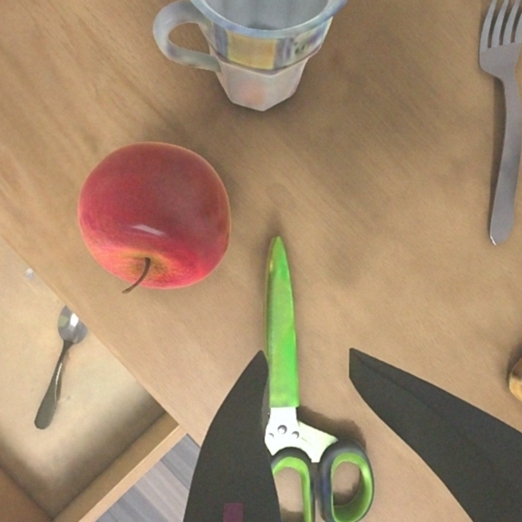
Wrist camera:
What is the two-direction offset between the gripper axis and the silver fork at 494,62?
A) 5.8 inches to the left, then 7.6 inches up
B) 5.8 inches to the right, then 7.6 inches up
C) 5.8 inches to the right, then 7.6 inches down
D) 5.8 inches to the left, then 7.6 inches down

B) 5.8 inches to the right, then 7.6 inches up

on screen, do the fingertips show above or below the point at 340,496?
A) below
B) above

B) above

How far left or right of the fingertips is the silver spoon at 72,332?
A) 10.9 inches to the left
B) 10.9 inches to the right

A) 10.9 inches to the left

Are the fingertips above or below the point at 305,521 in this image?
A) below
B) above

B) above

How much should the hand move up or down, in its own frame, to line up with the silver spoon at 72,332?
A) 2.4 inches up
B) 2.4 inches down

B) 2.4 inches down

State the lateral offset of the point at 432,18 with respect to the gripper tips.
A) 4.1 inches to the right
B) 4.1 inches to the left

A) 4.1 inches to the right

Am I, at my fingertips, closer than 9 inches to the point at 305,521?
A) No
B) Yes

B) Yes

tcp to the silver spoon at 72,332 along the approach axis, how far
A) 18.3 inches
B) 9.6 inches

B) 9.6 inches

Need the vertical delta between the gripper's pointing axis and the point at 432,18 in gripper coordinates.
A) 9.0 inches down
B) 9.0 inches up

B) 9.0 inches up

